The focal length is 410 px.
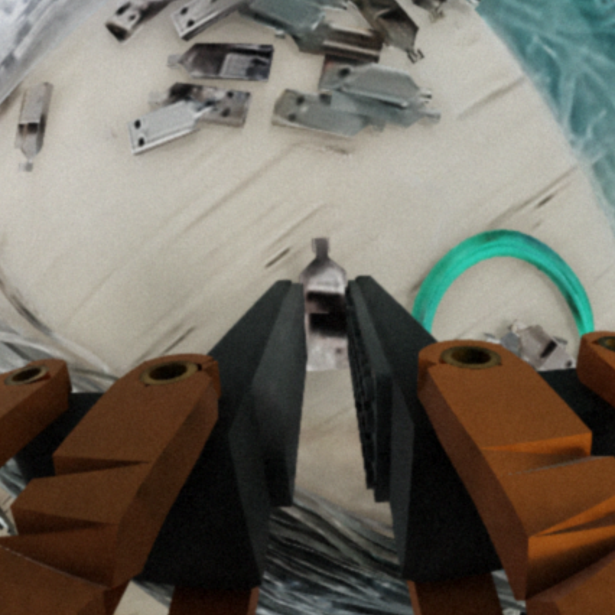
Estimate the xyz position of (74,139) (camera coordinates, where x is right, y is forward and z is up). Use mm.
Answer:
(-88, 128, 64)

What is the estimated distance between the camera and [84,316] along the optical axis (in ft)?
0.47

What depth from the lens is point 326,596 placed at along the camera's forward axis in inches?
6.04

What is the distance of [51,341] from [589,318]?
214 millimetres

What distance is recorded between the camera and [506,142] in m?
0.12

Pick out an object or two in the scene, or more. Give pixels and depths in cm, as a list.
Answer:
- green ring (432, 283): 12.7 cm

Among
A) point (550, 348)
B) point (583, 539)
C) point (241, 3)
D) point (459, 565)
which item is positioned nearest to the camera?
point (583, 539)

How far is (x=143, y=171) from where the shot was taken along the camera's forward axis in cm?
13.1

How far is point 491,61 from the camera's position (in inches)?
4.54

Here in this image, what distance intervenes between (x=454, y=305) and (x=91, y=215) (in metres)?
0.14

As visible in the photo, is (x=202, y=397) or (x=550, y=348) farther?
(x=550, y=348)

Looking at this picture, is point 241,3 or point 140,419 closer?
point 140,419

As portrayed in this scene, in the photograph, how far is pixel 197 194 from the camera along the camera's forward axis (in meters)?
0.13

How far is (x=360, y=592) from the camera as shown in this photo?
0.509 feet

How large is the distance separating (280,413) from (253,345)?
1.3 cm

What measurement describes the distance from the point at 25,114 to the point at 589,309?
0.23 metres

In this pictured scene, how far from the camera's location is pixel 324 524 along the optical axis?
0.16 m

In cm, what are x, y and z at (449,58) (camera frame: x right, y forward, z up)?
(4.7, 11.6, 8.6)
